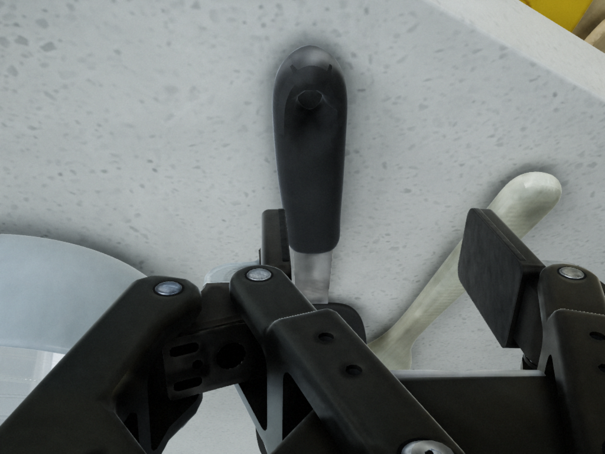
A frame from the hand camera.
**Question:** Checking: how far is the black spatula seen at (317, 216) from my camera right now?
1. 16.5cm 2. 41.8cm 3. 10.3cm 4. 26.2cm
**Answer:** 4

**Question:** Camera distance of the spot at pixel (480, 156)?
1. 26.3cm 2. 40.4cm
**Answer:** 1

**Question:** Which is nearer to us in this shot, the spot at pixel (211, 223) or the spot at pixel (260, 128)?
1. the spot at pixel (211, 223) 2. the spot at pixel (260, 128)
**Answer:** 2

**Question:** Estimate how far the black spatula seen at (317, 216) lies from the spot at pixel (260, 128) in the physical scene.
1. 4.6cm 2. 2.2cm
**Answer:** 1

**Question:** What distance separates the spot at pixel (243, 352) from the camera?
1. 12.2cm 2. 23.9cm 3. 46.8cm
**Answer:** 1

**Question:** Along the viewing direction, how far away is the spot at pixel (16, 330)?
1. 7.1cm 2. 23.9cm 3. 13.1cm 4. 43.9cm
**Answer:** 2

